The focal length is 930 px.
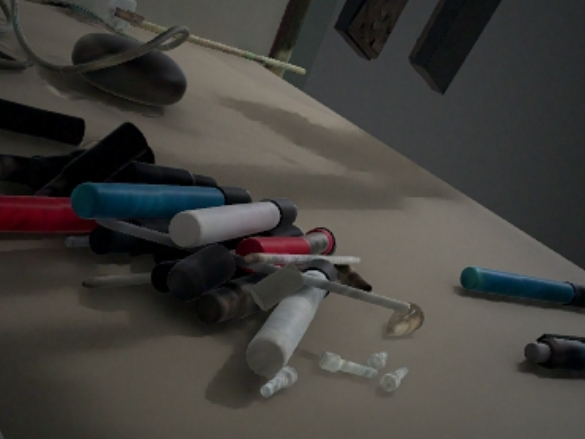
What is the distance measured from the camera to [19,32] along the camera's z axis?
1.607 feet

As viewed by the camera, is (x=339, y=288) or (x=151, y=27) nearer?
(x=339, y=288)

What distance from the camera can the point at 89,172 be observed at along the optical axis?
0.917 feet

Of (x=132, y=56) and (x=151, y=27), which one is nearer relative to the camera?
(x=132, y=56)

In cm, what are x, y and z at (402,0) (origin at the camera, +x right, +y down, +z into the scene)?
(3.5, -6.8, 28.9)

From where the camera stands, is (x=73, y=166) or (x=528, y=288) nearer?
(x=73, y=166)

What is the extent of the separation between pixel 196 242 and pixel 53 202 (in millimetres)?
46

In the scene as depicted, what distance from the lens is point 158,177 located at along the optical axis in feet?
0.979

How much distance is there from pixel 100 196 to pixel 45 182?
0.137ft

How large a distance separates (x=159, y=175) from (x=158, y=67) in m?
0.174

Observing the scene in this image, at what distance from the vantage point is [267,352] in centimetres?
22.1

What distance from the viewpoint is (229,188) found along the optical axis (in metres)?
0.315

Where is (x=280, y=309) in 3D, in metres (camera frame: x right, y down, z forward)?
(-0.003, 0.024, 0.243)

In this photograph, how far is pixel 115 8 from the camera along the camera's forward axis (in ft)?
2.195

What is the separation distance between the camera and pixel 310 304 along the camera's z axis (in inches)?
10.06

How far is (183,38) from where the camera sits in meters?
0.497

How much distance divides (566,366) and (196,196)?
14.3 centimetres
